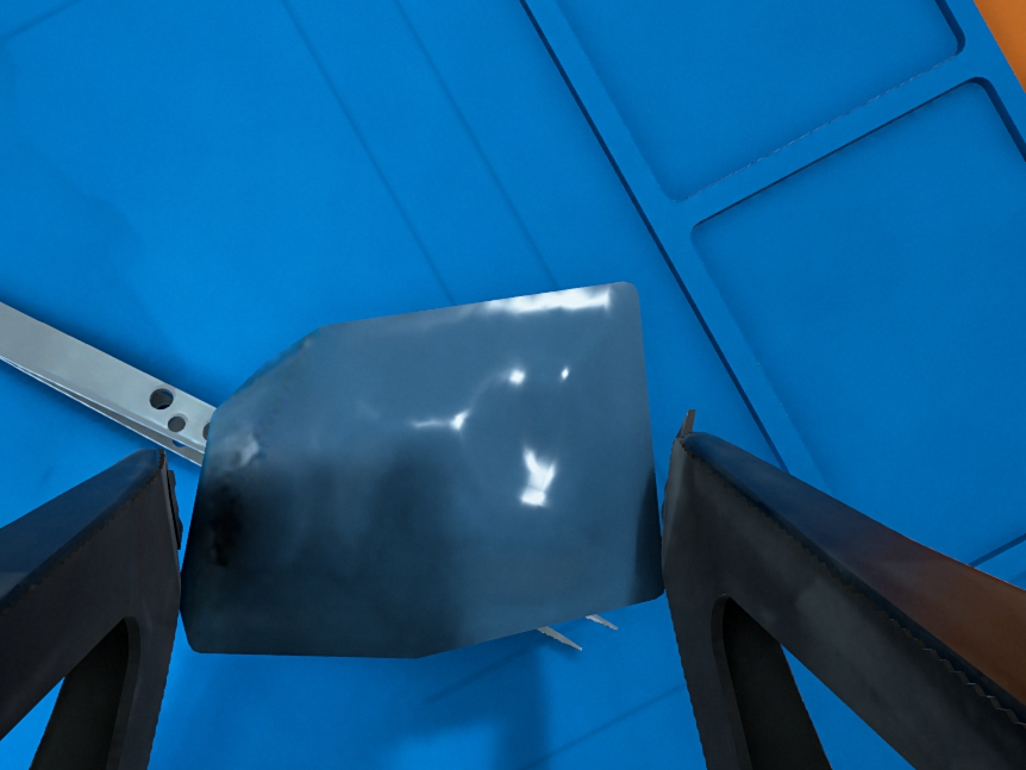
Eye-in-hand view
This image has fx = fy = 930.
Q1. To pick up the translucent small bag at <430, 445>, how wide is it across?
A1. approx. 5.2 cm

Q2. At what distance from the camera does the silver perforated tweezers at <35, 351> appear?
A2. approx. 16.7 cm

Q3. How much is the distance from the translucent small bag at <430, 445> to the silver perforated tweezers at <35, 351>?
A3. approx. 9.7 cm

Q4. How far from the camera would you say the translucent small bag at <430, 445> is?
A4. approx. 10.1 cm

